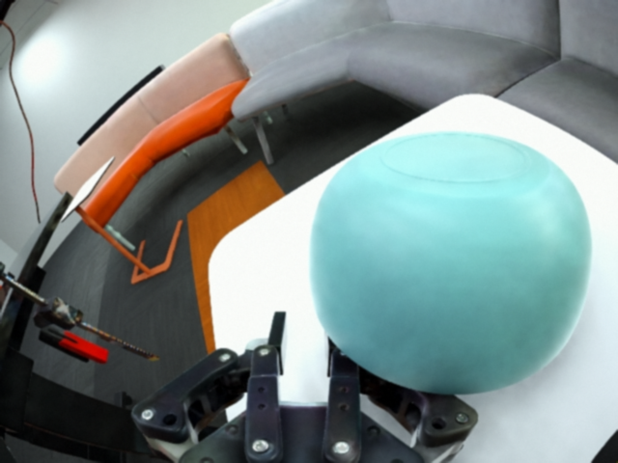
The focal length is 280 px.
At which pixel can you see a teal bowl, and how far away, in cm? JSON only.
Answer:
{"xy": [507, 267], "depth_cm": 7.3}

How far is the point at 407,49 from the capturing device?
91.4 cm

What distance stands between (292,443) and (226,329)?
17.6 cm

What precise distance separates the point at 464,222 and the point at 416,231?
0.016 m

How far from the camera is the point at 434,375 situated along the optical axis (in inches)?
3.49

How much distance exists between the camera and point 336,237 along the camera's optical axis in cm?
11.3

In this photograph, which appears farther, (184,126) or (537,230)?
(184,126)

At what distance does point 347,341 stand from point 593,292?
174 mm

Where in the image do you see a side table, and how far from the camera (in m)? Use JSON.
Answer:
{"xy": [156, 270], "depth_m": 1.518}

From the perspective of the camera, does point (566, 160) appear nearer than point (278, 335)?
No

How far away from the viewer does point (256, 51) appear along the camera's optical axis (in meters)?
1.621

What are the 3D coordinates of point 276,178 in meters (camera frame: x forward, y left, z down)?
(1.543, 0.178, -0.290)

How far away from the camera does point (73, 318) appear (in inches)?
8.99

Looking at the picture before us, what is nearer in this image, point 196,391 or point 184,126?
point 196,391

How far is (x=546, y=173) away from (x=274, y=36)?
1931 mm

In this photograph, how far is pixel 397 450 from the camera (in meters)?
0.072

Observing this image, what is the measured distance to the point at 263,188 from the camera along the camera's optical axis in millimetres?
1541

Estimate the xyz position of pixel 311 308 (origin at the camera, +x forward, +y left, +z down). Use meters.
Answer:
(0.217, -0.002, 0.060)

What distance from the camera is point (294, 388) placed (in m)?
0.180
